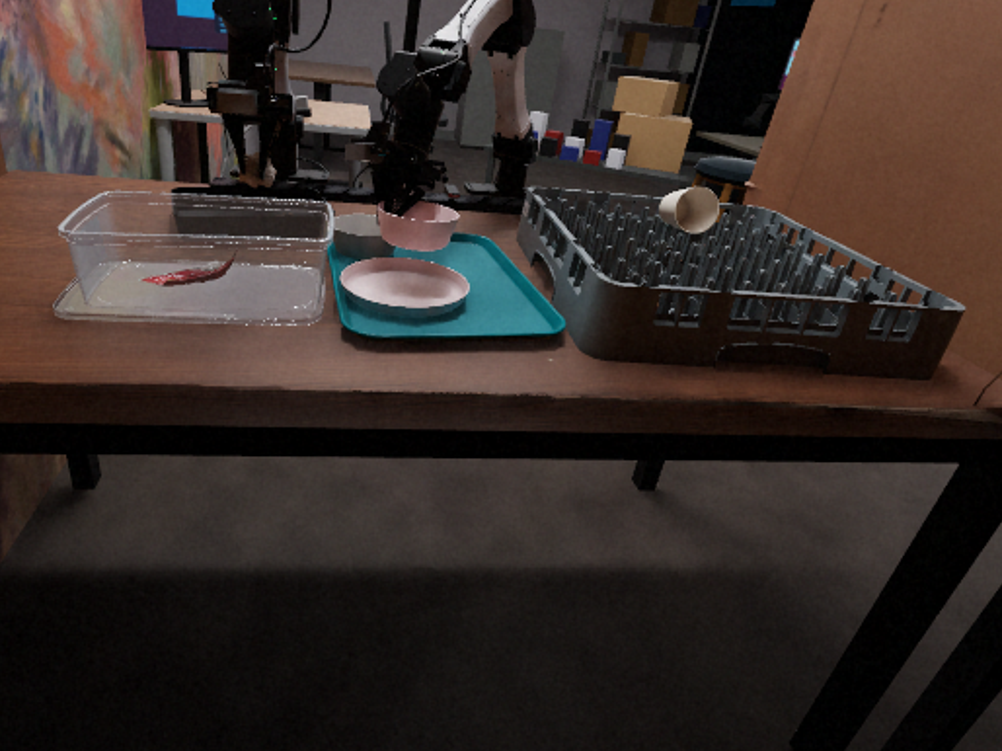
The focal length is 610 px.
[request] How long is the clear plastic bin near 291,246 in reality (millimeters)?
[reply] ~295 mm
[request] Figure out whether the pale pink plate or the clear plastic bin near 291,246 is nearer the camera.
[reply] the clear plastic bin
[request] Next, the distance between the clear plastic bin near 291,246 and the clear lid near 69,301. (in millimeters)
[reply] ~289 mm
